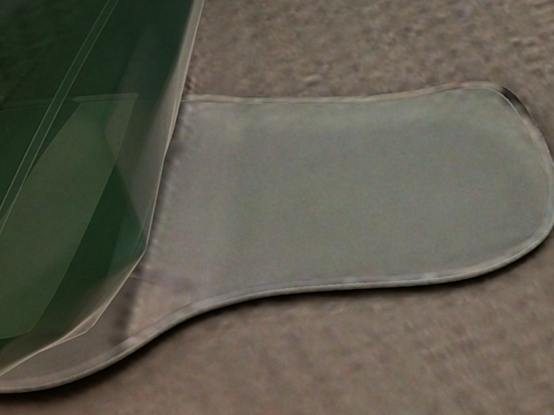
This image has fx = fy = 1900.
1. How far into the scene is the spot at (x=397, y=194), counting from the camera? In inches, please. Answer in JSON.
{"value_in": 24.4}
2. How far is the spot at (x=534, y=59) from where the picture was taken? In inches, please. Answer in JSON.
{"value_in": 26.3}
3. distance from camera to the spot at (x=539, y=19)? In inches, please. Answer in JSON.
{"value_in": 26.8}
4. What's the length of the vector from the spot at (x=185, y=117) to the spot at (x=534, y=59)? In inches, please. Answer in JSON.
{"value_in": 4.9}
5. Please report the distance between the lens and the spot at (x=434, y=342). In inches, please. Answer in JSON.
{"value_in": 23.1}
